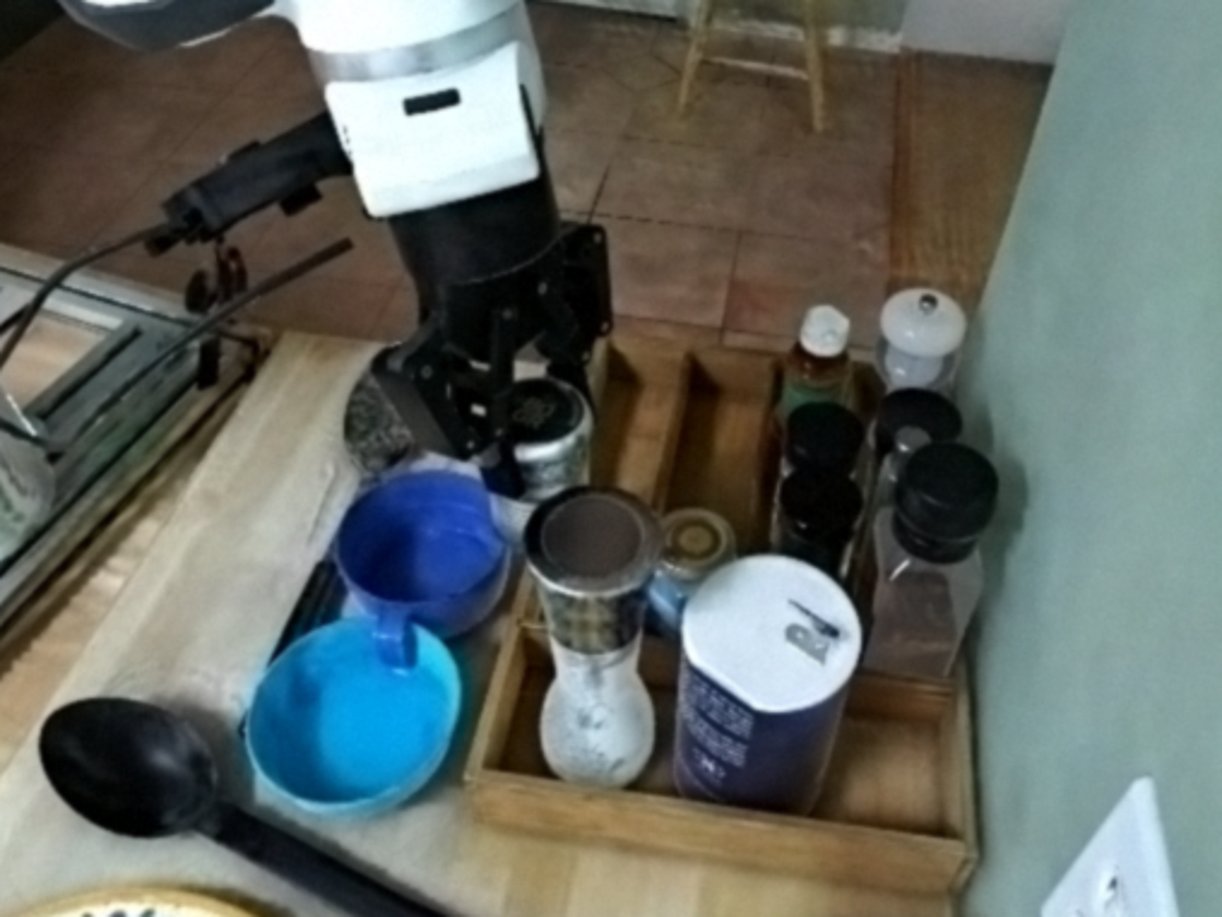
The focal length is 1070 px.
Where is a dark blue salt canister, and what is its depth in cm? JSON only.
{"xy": [782, 694], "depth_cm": 48.6}
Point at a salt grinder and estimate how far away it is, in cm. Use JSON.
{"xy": [612, 744], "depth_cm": 56.7}
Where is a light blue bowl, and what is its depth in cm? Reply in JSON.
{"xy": [318, 706], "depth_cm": 63.0}
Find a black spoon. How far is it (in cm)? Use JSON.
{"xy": [140, 797], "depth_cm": 58.9}
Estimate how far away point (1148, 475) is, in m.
0.392
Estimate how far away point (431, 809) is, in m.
0.594
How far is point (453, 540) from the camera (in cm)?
72.5
